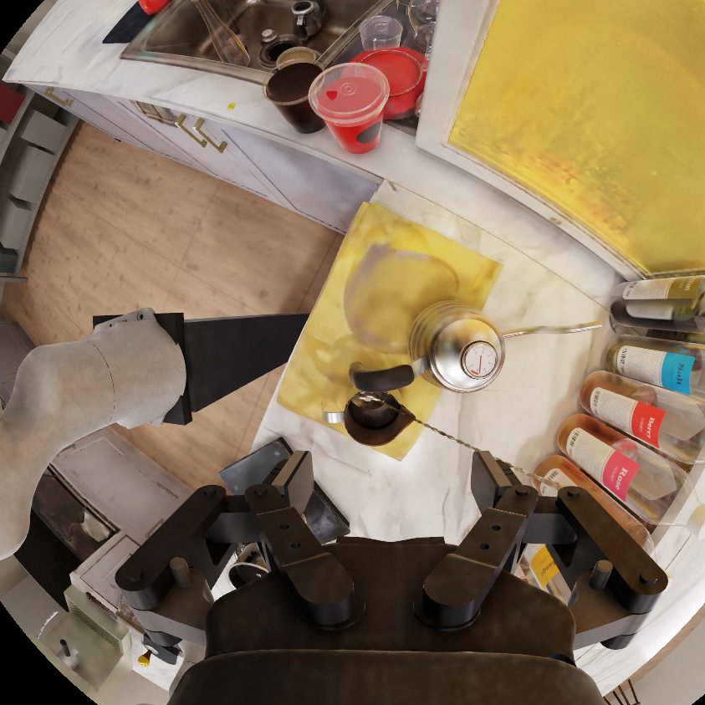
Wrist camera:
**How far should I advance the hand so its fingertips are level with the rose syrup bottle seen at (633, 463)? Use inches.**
The along-axis distance from the fingertips to the rose syrup bottle seen at (633, 463) works out to 5in.

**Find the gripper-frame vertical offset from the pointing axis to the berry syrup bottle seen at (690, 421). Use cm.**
The up/down move of the end effector in its own frame that lines it up with the berry syrup bottle seen at (690, 421) is 3cm down.

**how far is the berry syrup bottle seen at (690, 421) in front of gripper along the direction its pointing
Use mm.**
In the gripper's forward direction, the gap from the tips to the berry syrup bottle seen at (690, 421) measures 77mm.

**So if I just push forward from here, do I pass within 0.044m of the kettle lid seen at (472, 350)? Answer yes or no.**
no

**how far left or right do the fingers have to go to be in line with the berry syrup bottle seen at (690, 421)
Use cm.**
Relative to the jaws, the side-to-side position of the berry syrup bottle seen at (690, 421) is 30cm to the right.

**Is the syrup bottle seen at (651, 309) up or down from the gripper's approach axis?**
In the end effector's frame, the vertical direction toward the syrup bottle seen at (651, 309) is up.

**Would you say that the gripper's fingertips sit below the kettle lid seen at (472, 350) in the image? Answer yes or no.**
Yes.

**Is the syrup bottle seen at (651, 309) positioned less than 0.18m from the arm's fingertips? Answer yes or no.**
no

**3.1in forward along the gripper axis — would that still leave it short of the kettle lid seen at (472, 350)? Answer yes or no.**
yes

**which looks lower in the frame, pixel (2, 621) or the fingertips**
In the frame, pixel (2, 621) appears lower than the fingertips.

